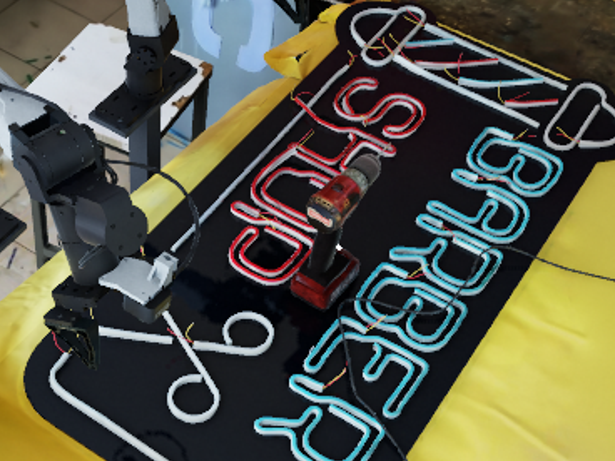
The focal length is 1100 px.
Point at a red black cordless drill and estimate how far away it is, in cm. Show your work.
Location: (321, 266)
Endpoints: (315, 306), (351, 163)
Size in the image = √((351 - 315)² + (306 - 163)²) = 147 px
Actual size ≈ 22.3 cm
Distance = focal length · actual size / size in the image = 1100 · 22.3 / 147 = 166.9 cm
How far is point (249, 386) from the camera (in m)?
1.530
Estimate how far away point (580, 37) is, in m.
2.115
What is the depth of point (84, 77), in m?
2.273
